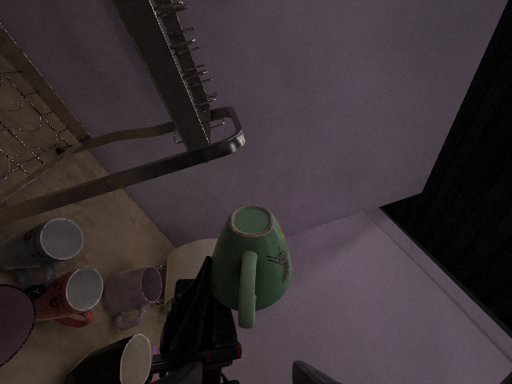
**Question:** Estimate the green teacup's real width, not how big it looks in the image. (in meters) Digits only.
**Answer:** 0.084

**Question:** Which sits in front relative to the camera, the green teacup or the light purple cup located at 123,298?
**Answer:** green teacup

